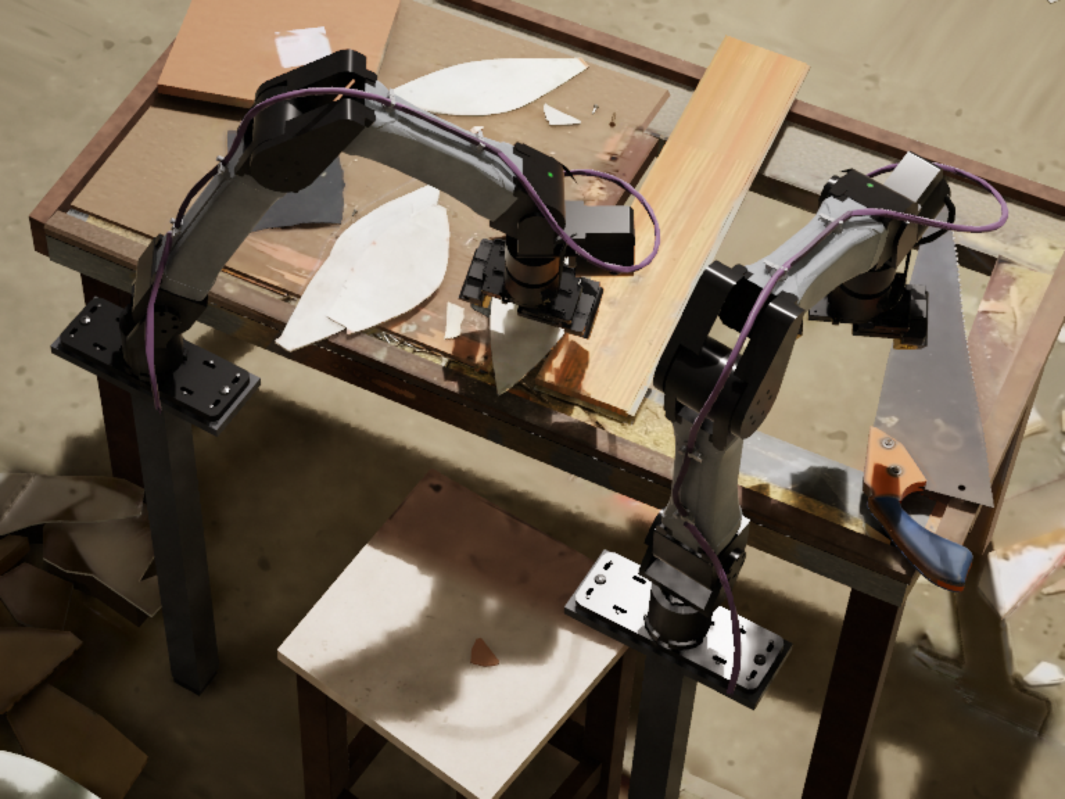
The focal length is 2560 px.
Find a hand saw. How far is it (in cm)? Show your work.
Pixel: (931, 440)
Edge pixels: (875, 420), (978, 408)
Apparent span = sqrt((978 - 875)^2 + (420 - 408)^2) = 104 px
Physical span: about 11.1 cm
Distance = focal length * physical span / apparent span = 2560 * 11.1 / 104 = 273.2 cm
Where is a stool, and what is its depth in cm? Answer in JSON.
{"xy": [388, 662], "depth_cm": 266.5}
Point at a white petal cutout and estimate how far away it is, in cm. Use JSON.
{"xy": [452, 96], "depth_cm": 293.3}
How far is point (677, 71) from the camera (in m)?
2.960
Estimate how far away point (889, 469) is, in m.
2.599
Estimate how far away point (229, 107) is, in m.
2.914
